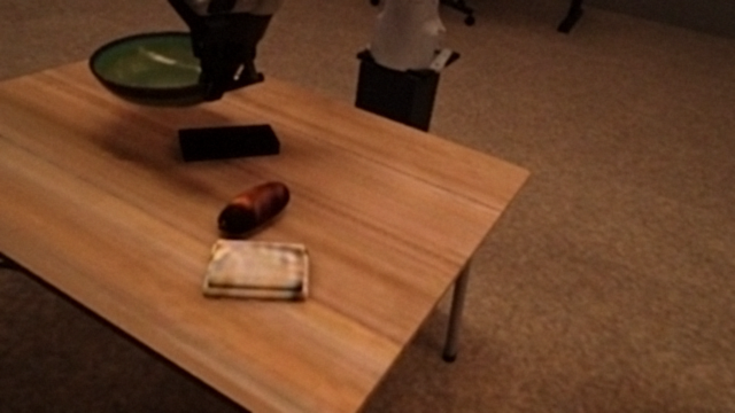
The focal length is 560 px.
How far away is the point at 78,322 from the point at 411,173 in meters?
0.739

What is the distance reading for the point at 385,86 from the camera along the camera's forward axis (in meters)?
1.232

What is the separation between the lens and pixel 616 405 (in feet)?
3.616

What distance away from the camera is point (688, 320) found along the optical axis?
134.4 cm

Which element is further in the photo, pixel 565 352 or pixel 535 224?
pixel 535 224

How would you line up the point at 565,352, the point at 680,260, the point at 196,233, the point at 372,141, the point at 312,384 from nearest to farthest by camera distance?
the point at 312,384 → the point at 196,233 → the point at 372,141 → the point at 565,352 → the point at 680,260

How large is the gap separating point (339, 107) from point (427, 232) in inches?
15.00

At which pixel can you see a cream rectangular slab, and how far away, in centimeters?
[267, 273], 58.9 centimeters

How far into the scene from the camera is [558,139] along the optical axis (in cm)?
212.6

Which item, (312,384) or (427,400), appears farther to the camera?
(427,400)

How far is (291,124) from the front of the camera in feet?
3.051

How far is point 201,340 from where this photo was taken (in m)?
0.529

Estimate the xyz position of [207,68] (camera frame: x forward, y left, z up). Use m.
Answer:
(0.698, 0.199, 0.172)

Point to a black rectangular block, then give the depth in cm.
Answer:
[252, 135], 83.1 cm

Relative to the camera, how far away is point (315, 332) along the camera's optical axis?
0.556 m

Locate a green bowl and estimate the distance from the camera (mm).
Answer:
(169, 72), 830 mm

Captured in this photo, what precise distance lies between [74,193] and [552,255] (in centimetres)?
118.2

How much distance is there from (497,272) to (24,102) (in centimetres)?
106.2

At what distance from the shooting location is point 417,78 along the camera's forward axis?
1191 mm

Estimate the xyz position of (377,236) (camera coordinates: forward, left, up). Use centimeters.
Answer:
(70.1, -1.2, -3.8)
